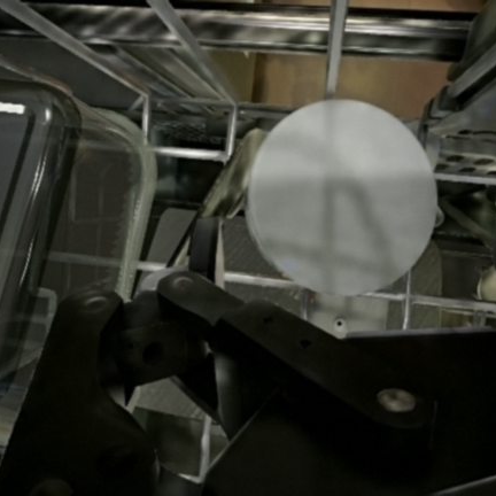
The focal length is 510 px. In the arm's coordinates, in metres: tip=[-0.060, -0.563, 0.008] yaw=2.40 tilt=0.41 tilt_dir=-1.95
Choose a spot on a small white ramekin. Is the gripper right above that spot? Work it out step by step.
Small white ramekin: at (345, 165)
Where the gripper would land: (348, 220)
Offset right in the image ~ -0.001 m
Offset up in the image ~ 0.020 m
Image right, in the arm's axes = (cos(yaw), sin(yaw)) = (cos(2.40), sin(2.40)) = (-0.737, 0.675)
Image up, in the arm's axes = (-sin(yaw), cos(yaw)) = (-0.675, -0.737)
Move = offset right * image right + offset up * image up = -0.001 * (-0.737, 0.675) + 0.020 * (-0.675, -0.737) = (-0.013, -0.015) m
New position = tip + move = (-0.060, -0.563) + (-0.013, -0.015) = (-0.073, -0.578) m
Distance to move = sqrt((-0.013)**2 + (-0.015)**2) = 0.01985 m
Lined up (within 0.02 m)? 0.01985 < 0.02, so yes
